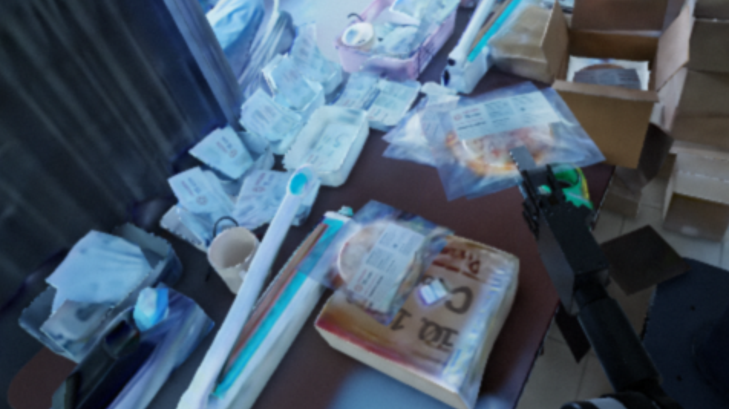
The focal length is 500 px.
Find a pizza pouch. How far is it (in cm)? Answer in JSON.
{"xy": [455, 144], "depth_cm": 74.8}
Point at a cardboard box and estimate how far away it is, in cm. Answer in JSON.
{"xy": [715, 190], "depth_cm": 156.1}
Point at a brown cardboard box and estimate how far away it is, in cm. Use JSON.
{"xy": [627, 13], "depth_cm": 98.5}
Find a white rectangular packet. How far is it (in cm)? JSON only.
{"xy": [251, 187], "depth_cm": 107.1}
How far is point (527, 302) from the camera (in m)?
0.849
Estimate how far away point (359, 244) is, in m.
0.873
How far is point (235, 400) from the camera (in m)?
0.756
